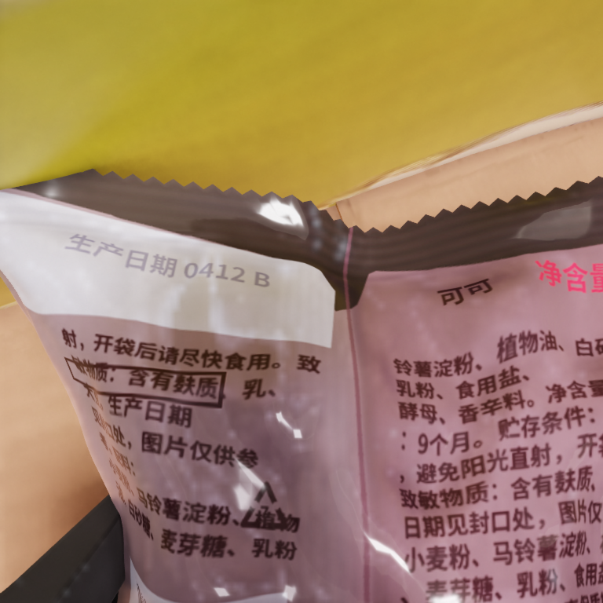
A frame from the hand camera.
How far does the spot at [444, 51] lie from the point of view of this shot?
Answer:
Around 4.0 in.
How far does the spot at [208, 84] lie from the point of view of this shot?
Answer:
That's 3.3 in.
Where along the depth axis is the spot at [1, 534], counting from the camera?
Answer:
Approximately 6.8 in.
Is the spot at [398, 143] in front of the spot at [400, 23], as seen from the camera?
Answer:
no
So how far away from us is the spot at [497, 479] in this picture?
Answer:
The camera is 3.1 in from the spot at [497, 479].
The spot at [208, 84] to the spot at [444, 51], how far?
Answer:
It's about 1.5 in.
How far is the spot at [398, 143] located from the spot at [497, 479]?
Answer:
The distance is about 3.3 in.
